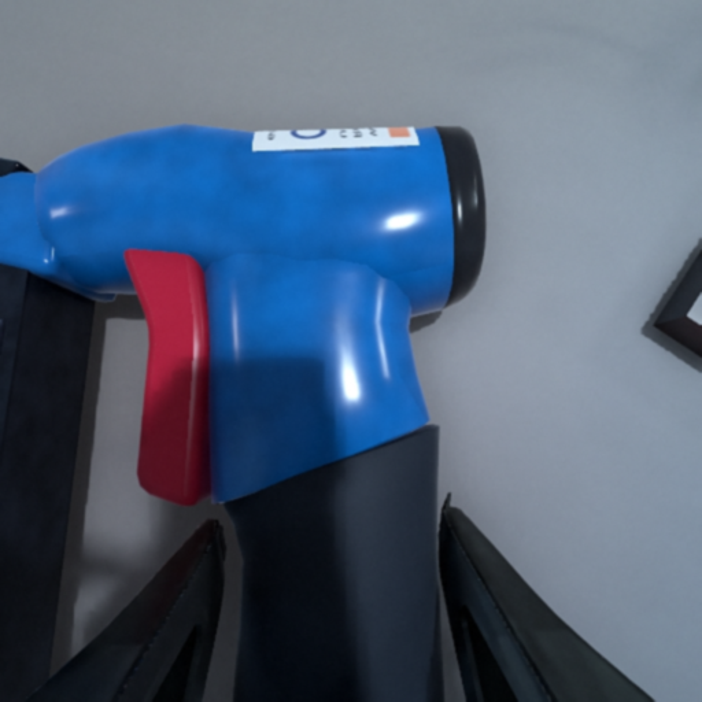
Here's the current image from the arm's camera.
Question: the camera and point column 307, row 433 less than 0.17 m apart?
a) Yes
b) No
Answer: a) Yes

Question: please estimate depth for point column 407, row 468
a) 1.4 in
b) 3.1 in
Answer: b) 3.1 in

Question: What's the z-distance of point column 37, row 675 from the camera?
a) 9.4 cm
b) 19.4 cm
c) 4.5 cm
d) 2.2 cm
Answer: a) 9.4 cm

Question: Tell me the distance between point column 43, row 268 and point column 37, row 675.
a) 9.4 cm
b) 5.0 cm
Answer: a) 9.4 cm

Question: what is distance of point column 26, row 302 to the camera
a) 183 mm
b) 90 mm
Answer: b) 90 mm

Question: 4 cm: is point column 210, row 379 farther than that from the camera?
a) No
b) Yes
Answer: b) Yes

